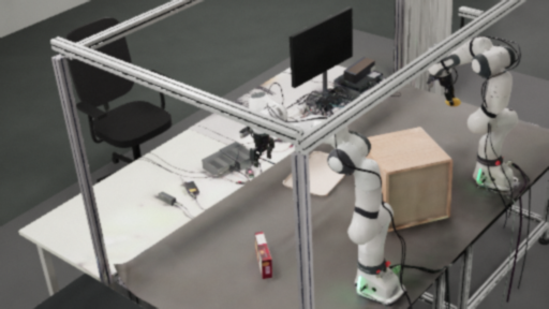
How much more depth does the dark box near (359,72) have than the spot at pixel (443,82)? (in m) 0.79 meters
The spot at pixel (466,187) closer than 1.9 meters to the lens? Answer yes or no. no
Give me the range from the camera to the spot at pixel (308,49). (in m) 4.81 meters
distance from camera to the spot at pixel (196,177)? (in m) 4.48 meters
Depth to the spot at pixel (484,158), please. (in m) 4.20 meters
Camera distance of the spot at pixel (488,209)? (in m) 4.09 meters
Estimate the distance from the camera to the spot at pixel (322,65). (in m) 4.97 meters
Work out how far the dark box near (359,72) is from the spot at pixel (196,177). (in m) 1.39 meters
